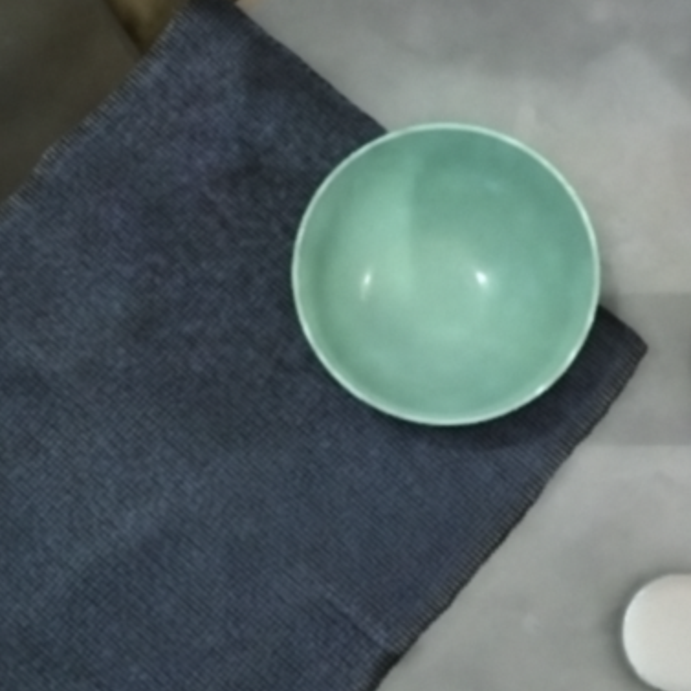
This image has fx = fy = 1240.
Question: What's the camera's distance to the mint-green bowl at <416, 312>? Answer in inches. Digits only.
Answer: 26.5

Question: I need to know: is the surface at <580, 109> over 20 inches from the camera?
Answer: yes

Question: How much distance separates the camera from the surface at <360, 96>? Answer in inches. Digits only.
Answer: 27.5

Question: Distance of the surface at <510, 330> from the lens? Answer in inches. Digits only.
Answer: 26.1

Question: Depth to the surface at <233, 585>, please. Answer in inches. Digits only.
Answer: 25.9

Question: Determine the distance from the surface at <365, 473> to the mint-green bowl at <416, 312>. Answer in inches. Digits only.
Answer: 3.6

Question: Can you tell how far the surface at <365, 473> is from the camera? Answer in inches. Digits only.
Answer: 26.1

